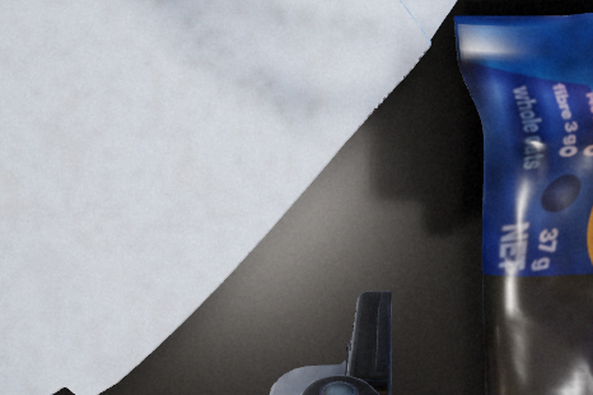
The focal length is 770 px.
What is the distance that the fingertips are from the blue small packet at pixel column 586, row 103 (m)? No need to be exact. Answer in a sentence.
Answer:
The gap between the jaw tips and the blue small packet at pixel column 586, row 103 is about 0.05 m.
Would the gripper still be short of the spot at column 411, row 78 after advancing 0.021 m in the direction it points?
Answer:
Yes.
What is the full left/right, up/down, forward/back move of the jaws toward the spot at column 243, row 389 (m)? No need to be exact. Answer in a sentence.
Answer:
The hand-frame displacement from the fingertips to the spot at column 243, row 389 is 0.08 m left, 0.04 m down and 0.05 m forward.
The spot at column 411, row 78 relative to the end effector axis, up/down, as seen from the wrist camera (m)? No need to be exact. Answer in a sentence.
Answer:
Looking through the wrist camera, the vertical separation between the gripper's forward line and the spot at column 411, row 78 is 0.05 m up.
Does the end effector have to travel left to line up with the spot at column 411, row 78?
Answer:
Yes.
